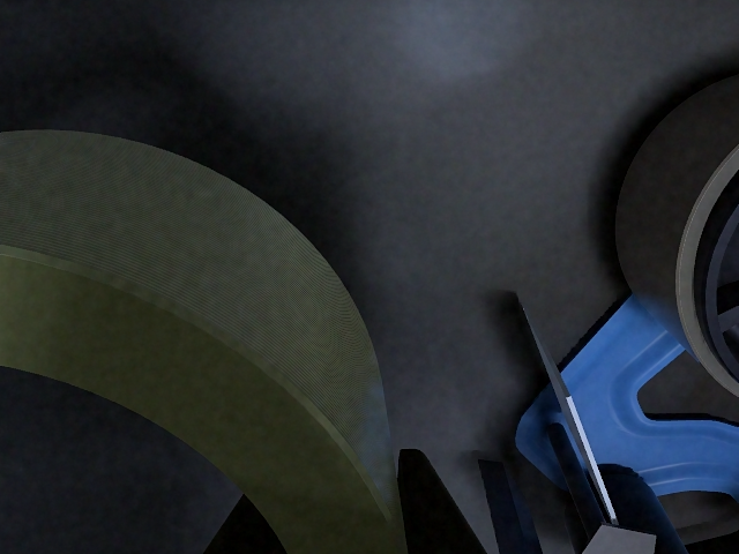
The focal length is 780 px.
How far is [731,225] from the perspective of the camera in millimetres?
176

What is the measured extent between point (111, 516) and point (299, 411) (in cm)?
22.5

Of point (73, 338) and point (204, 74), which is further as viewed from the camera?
point (204, 74)

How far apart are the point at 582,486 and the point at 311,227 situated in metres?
0.11

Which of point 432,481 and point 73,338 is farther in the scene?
point 432,481

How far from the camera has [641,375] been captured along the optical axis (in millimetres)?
249

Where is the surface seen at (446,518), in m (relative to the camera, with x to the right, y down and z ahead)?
(0.008, 0.027, 0.086)

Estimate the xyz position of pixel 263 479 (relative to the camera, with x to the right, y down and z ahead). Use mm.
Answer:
(-11, 21, 79)

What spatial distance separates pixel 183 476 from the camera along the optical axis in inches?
10.53

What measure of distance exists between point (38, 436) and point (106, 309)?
21.5cm

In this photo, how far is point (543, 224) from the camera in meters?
0.23

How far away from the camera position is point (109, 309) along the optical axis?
71 millimetres

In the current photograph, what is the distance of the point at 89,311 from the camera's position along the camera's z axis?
0.07 metres

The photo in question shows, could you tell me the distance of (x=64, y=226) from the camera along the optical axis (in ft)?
0.25

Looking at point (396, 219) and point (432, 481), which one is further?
point (396, 219)

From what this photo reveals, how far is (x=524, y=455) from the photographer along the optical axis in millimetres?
260
